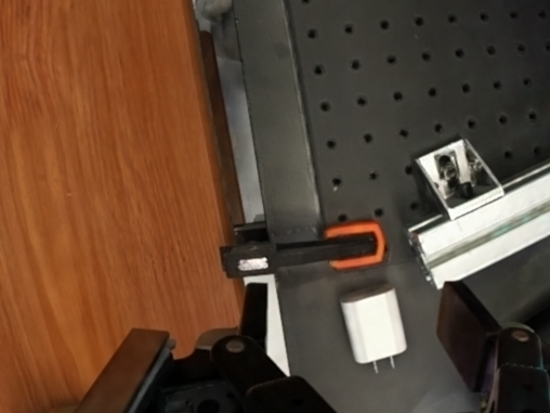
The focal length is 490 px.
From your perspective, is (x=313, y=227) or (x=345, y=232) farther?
(x=313, y=227)

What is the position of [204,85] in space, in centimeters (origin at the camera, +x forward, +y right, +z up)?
(32.3, -4.8, 8.2)

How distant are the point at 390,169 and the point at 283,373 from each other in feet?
0.80

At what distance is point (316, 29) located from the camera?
319mm

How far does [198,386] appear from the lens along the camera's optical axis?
10.9 centimetres

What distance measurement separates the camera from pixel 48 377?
343 mm

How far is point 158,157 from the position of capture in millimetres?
323

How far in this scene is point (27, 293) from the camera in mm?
336

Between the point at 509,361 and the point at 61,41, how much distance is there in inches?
13.14

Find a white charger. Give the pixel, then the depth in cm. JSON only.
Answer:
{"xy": [374, 328], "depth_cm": 32.8}

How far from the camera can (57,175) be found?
0.33 meters

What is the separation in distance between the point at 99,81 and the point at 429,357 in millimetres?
316

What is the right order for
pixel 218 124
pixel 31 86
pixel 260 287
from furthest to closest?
pixel 218 124 → pixel 31 86 → pixel 260 287

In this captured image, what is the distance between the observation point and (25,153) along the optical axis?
12.77 inches

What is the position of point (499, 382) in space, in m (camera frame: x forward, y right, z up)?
(0.094, 0.048, -0.037)

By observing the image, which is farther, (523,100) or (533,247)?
(533,247)

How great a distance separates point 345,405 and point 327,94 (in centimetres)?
23.4

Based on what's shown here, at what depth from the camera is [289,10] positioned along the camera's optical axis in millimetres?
318
